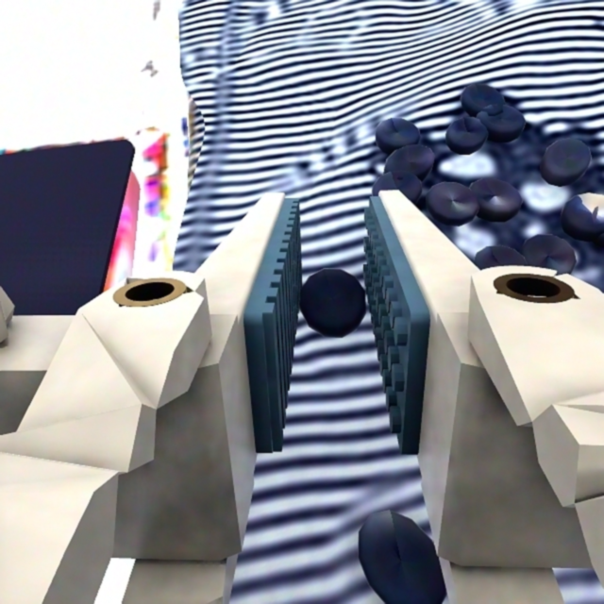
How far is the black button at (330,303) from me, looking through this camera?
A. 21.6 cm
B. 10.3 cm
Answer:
B
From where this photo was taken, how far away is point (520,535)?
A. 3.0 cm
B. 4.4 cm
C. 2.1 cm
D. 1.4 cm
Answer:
B
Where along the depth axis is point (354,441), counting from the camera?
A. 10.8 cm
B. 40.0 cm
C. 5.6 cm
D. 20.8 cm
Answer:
A
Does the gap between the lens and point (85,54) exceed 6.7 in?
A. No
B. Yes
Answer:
B
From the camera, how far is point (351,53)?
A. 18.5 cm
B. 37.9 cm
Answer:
A
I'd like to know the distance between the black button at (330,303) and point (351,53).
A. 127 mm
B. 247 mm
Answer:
A
